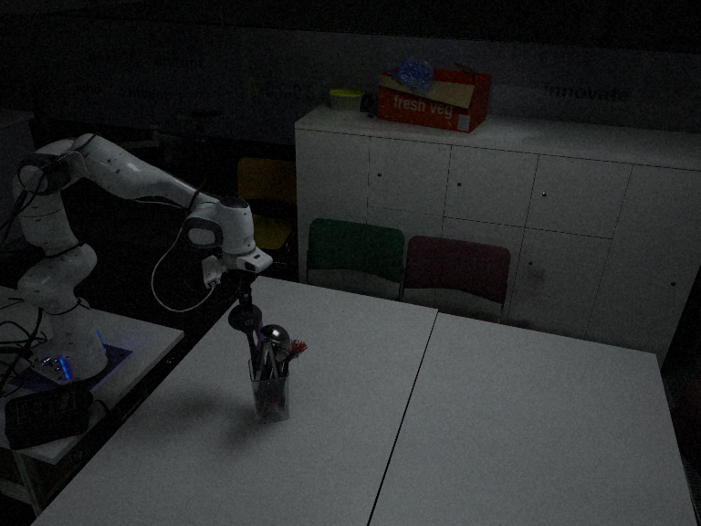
* **camera depth of the black box at (24, 427) (m):** 1.5
* **the long utensil at (267, 342) camera distance (m):** 1.4
* **more distant: the clear utensil holder at (266, 394) or the carton at (460, 106):** carton
* **depth at the green chair at (381, 257) (m):** 2.7
* **pixel (455, 323) observed depth (m):** 2.0
* **nearest to cam (pixel (612, 378)|pixel (496, 321)):** pixel (612, 378)
